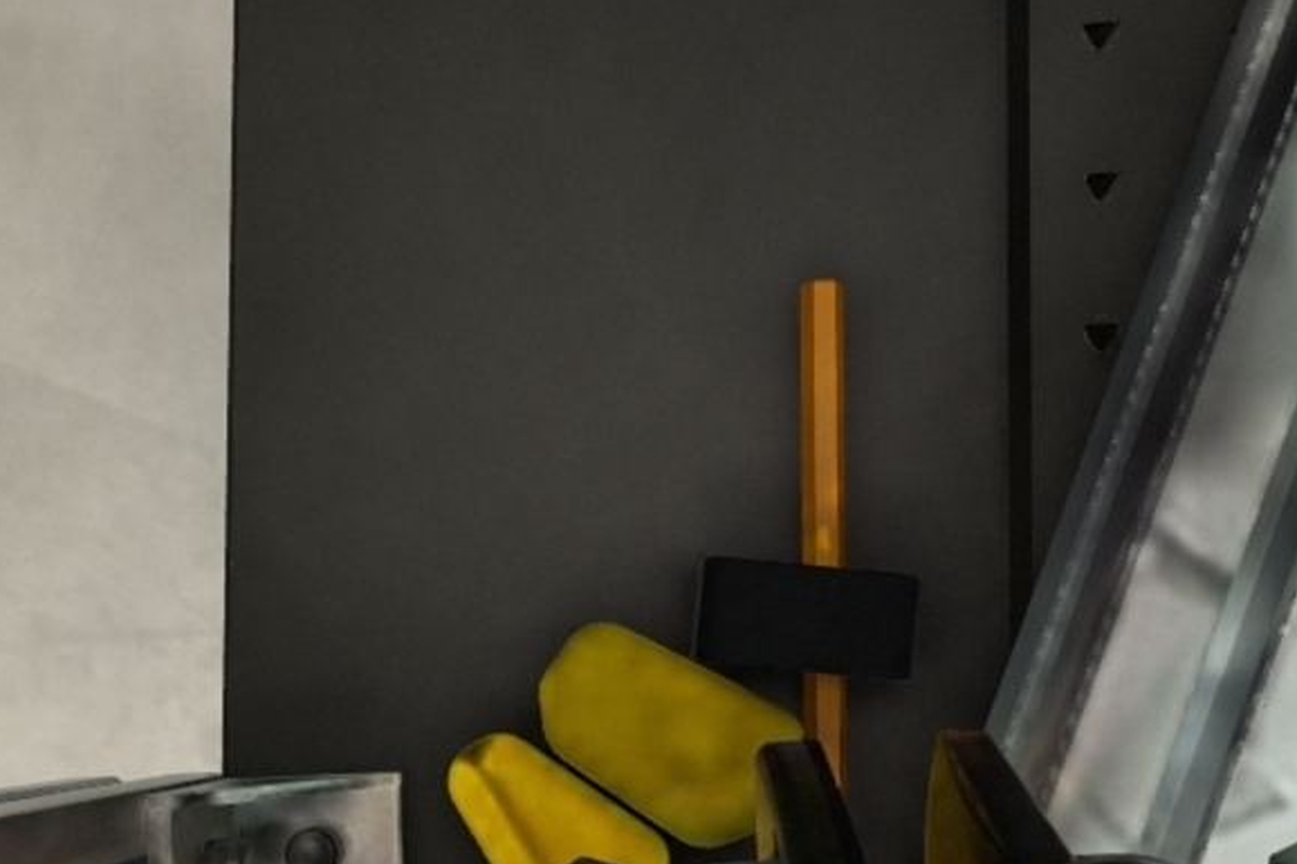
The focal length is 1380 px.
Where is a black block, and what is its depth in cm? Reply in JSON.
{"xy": [804, 636], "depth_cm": 22.8}
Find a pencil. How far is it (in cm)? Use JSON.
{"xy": [822, 360], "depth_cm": 23.7}
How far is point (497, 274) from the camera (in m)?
0.242
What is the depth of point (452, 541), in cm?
24.2
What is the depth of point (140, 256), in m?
0.982
